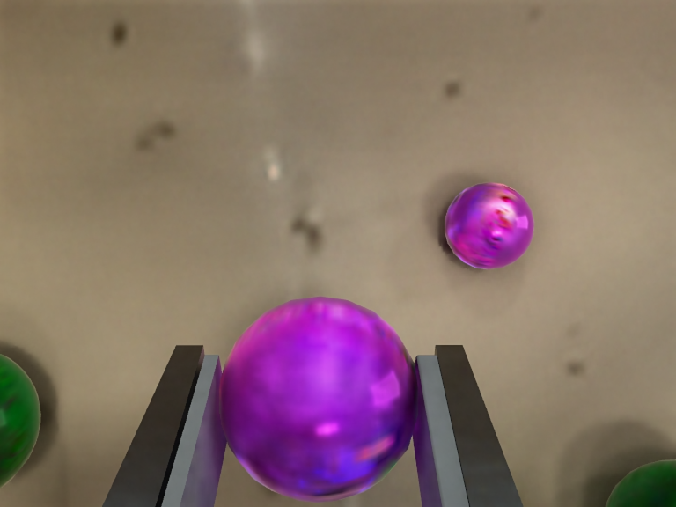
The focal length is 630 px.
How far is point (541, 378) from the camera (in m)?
0.23
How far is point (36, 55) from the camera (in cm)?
22.0
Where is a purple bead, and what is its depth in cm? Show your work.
Position in the image: (335, 358)
Edge pixels: (318, 296), (318, 502)
Apparent size = 502 - 296 = 206 px
Physical size ≈ 2.8 cm
Depth = focal length × physical size / apparent size = 630 × 2.8 / 206 = 8.6 cm
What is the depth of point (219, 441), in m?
0.09
